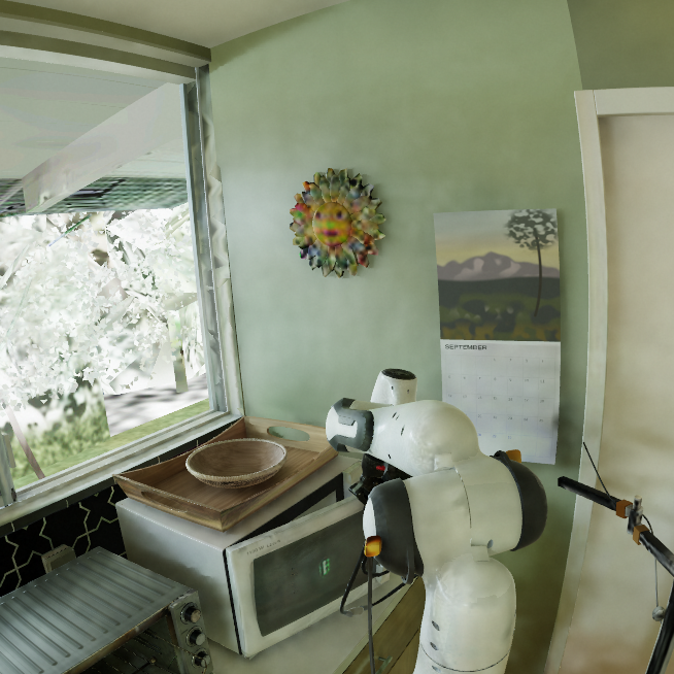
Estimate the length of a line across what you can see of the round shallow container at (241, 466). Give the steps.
True size ≈ 23.9 cm
Opposite edges: (186, 468), (286, 459)
Apparent size = √((286 − 186)² + (468 − 459)²) = 100 px
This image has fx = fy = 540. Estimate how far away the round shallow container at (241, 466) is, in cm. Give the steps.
Depth = focal length × true size ÷ apparent size = 540 × 23.9 ÷ 100 = 129.1 cm
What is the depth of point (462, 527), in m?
0.538
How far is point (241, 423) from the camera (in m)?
1.604
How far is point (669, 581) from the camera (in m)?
1.068
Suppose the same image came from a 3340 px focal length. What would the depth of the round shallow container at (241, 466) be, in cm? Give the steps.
Depth = focal length × true size ÷ apparent size = 3340 × 23.9 ÷ 100 = 798.3 cm
